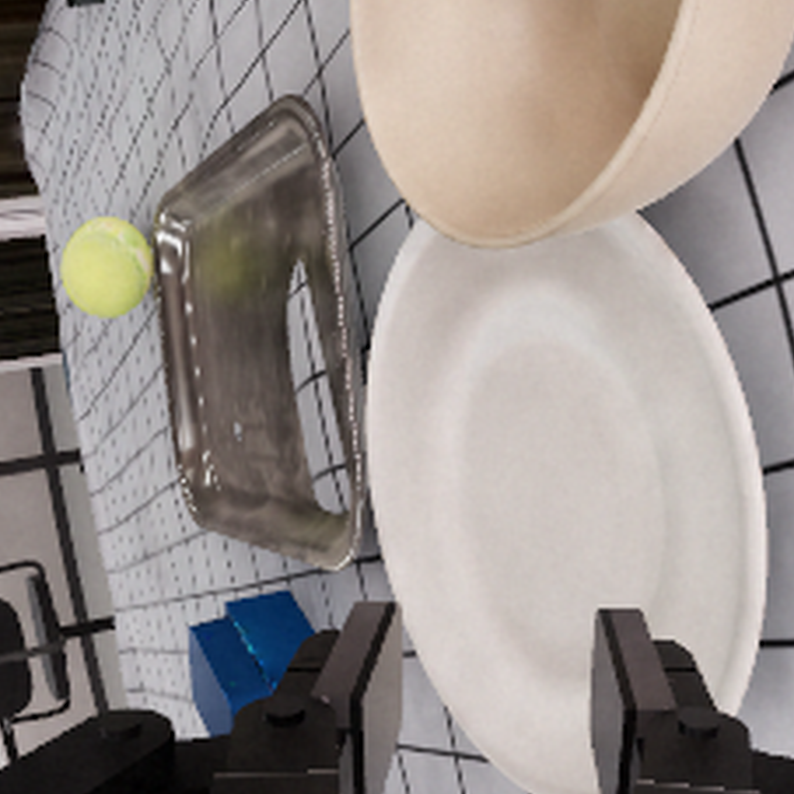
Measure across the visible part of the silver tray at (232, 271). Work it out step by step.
Physical size ~ 18.7 cm
Edges: (236, 132), (281, 555)
Size in the image = sqrt((281 - 236)**2 + (555 - 132)**2) = 425 px
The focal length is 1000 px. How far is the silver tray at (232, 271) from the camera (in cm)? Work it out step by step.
Distance = focal length * physical size / size in the image = 1000 * 18.7 / 425 = 44.0 cm
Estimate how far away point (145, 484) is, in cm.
73.3
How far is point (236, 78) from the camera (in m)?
0.432
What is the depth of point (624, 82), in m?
0.215
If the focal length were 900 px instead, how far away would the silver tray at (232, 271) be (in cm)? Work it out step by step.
Distance = focal length * physical size / size in the image = 900 * 18.7 / 425 = 39.6 cm
